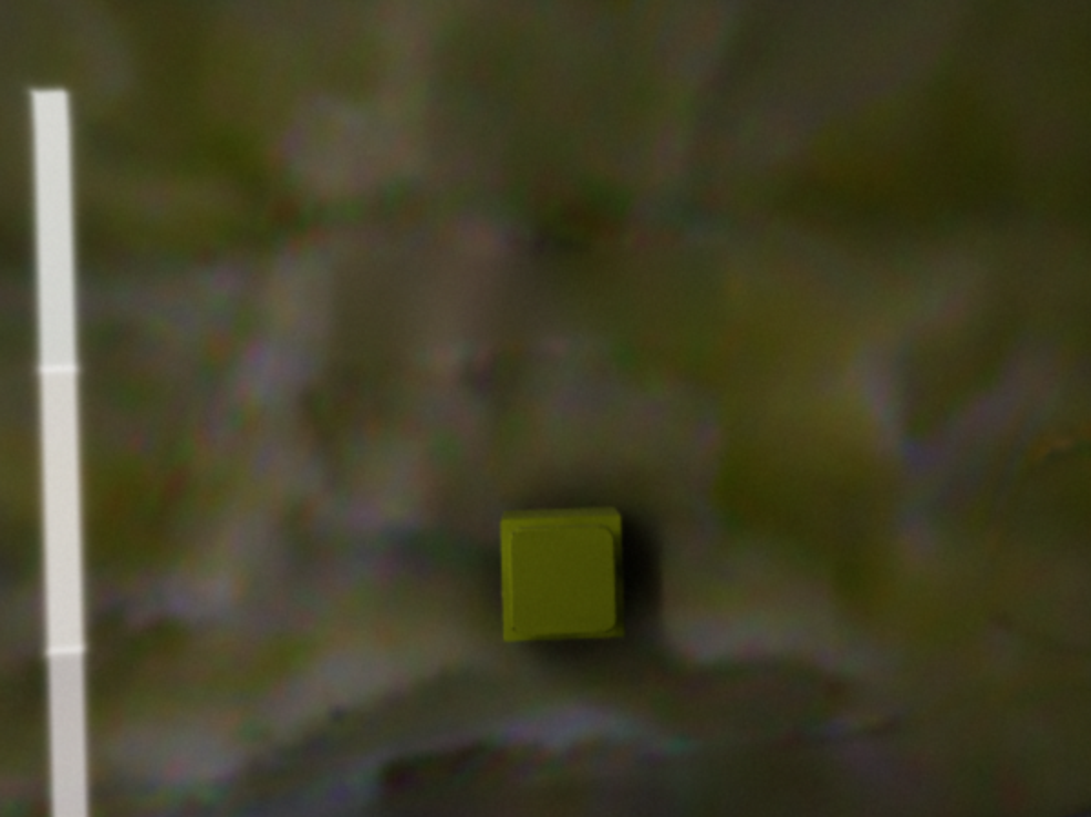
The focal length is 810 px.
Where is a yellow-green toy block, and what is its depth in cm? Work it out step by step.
Position in the image: (548, 555)
Edge pixels: (560, 508), (564, 638)
Span in pixels = √((564 - 560)² + (638 - 508)²) = 130 px
True span ≈ 1.7 cm
Depth = focal length · true span / span in pixels = 810 · 1.7 / 130 = 10.6 cm
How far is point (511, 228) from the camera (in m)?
0.117
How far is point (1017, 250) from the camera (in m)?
0.119
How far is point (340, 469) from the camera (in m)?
0.115
